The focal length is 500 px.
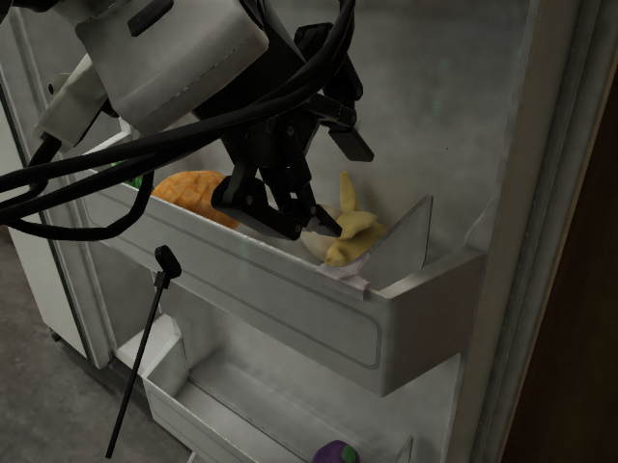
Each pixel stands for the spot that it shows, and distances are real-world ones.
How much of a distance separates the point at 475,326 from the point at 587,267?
0.903ft

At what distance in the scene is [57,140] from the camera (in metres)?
0.282

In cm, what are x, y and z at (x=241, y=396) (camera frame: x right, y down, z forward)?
(-10.3, 25.5, 77.2)

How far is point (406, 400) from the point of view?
618 mm

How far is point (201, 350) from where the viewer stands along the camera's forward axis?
2.716 feet

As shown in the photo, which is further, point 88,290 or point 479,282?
point 88,290

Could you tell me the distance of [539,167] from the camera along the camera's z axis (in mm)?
382

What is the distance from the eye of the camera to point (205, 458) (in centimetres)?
68.4

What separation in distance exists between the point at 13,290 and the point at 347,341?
6.308ft

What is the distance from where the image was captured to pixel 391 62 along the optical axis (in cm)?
44.1

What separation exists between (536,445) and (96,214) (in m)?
0.703

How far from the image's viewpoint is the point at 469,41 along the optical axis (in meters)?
0.394

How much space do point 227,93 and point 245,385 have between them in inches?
24.62

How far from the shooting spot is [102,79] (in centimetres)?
19.7

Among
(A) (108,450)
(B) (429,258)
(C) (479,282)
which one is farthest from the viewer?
(B) (429,258)

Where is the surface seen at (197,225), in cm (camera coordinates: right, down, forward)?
(-9.4, -0.5, 42.3)

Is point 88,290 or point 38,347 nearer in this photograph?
point 88,290
